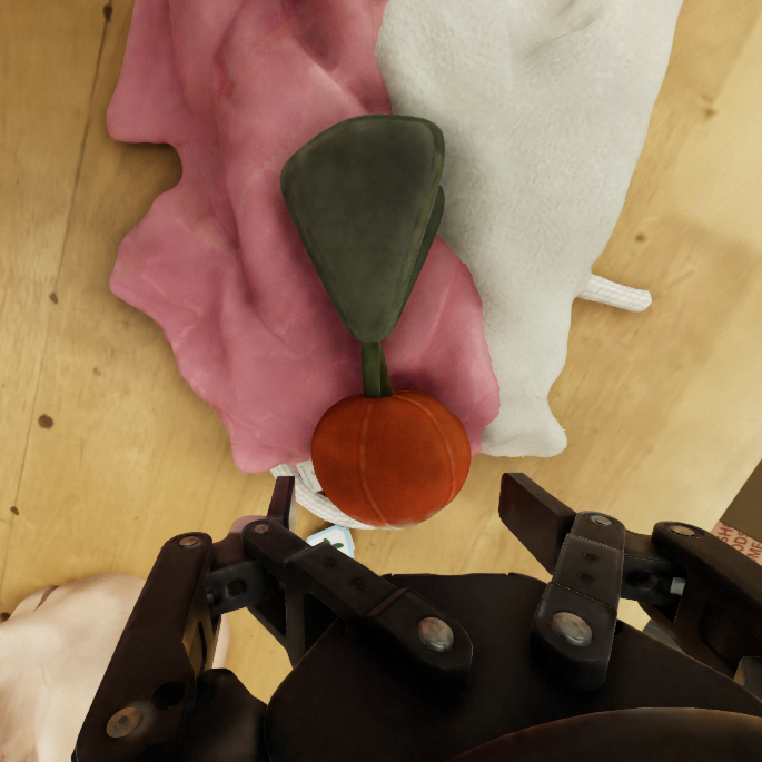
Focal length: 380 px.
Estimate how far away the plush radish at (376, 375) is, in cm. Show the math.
Physical size ~ 17.0 cm
Opposite edges: (355, 116), (389, 529)
Size in the image = sqrt((389 - 355)**2 + (529 - 116)**2) = 414 px
Distance from the camera = focal length * physical size / size in the image = 380 * 17.0 / 414 = 15.6 cm
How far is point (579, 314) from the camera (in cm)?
22.5
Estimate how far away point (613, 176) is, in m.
0.150
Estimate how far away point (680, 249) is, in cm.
21.6
